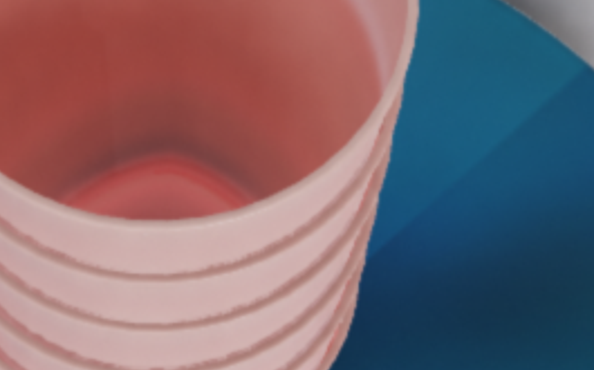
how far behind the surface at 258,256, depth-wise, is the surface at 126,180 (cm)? My estimate is 12.0 cm.
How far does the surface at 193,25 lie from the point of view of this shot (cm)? About 49.7 cm.
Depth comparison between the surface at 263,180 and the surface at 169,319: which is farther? My answer is the surface at 263,180.
